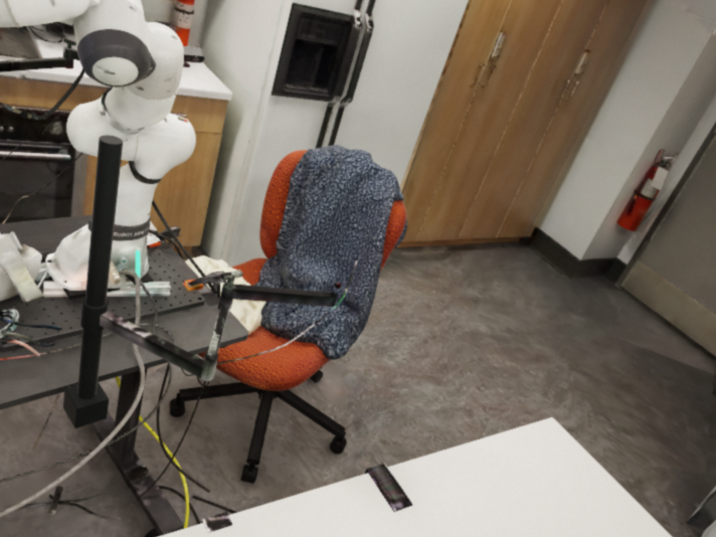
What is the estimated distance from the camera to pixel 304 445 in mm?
2228

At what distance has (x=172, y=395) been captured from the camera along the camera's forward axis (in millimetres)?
2238

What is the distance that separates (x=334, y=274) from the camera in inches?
77.86

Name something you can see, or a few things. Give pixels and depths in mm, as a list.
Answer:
- orange chair (280, 362): 1809 mm

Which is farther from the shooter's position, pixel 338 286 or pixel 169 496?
pixel 169 496

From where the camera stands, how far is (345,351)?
1.891 metres

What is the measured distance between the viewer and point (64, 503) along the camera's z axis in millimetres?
1766

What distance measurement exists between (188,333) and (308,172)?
75.9 cm

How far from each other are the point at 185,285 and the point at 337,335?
1.798 ft

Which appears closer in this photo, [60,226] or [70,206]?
[60,226]

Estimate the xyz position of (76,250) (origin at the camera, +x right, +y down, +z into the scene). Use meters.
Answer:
(-0.612, -0.038, 1.335)

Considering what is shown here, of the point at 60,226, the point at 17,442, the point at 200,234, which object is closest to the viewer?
the point at 60,226

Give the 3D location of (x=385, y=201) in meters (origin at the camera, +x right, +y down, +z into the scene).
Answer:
(0.085, -0.208, 1.923)

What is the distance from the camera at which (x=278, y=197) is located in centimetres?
206.7

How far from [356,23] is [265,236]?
941 mm

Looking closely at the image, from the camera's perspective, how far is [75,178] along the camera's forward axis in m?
2.380

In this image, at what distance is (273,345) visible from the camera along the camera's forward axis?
1870 millimetres

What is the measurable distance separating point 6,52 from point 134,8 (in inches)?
58.95
